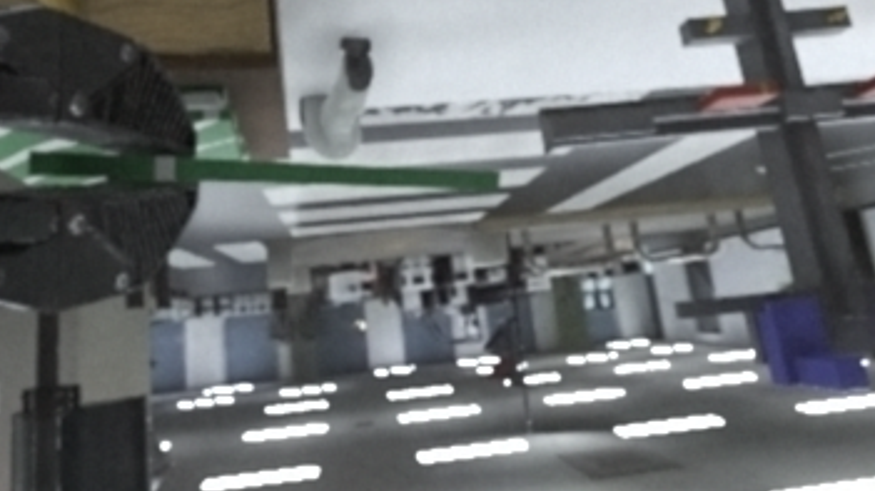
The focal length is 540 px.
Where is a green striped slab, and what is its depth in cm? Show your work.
Pixel: (380, 175)
Endpoints: (27, 163), (500, 178)
Apparent size = √((500 − 27)² + (178 − 163)²) = 473 px
True size ≈ 14.9 cm
Depth = focal length × true size / apparent size = 540 × 14.9 / 473 = 17.0 cm
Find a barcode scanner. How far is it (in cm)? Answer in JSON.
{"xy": [345, 103], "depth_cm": 52.9}
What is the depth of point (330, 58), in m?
0.553
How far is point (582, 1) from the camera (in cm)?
49.5
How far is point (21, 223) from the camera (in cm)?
10.9
